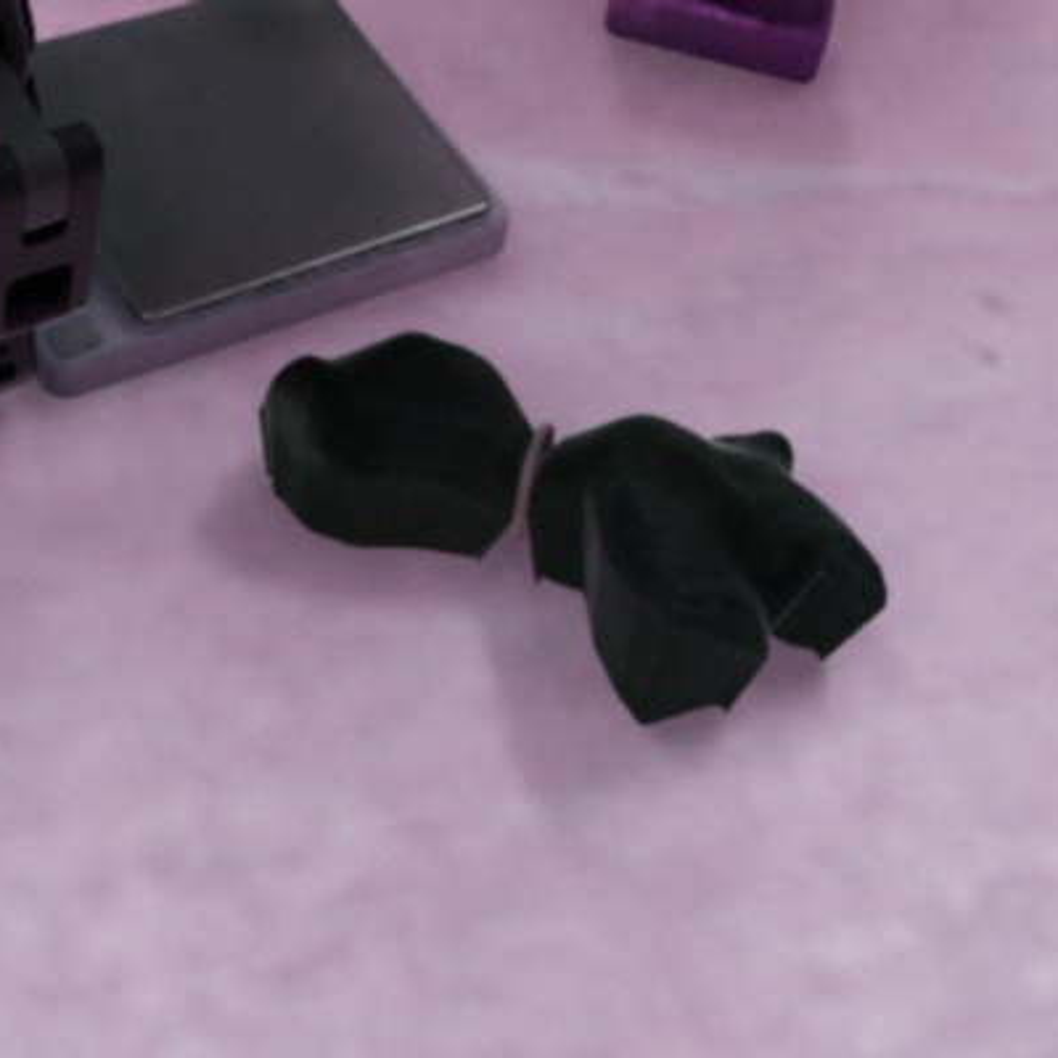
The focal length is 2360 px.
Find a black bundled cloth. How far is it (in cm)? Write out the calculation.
Location: (720, 564)
Opposite edges: (333, 357), (832, 651)
Size in the image = sqrt((832 - 333)**2 + (651 - 357)**2) = 579 px
True size ~ 13.2 cm
Depth = focal length * true size / size in the image = 2360 * 13.2 / 579 = 53.8 cm
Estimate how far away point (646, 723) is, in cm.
52.8
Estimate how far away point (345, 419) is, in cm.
52.4
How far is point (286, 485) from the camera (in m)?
0.545
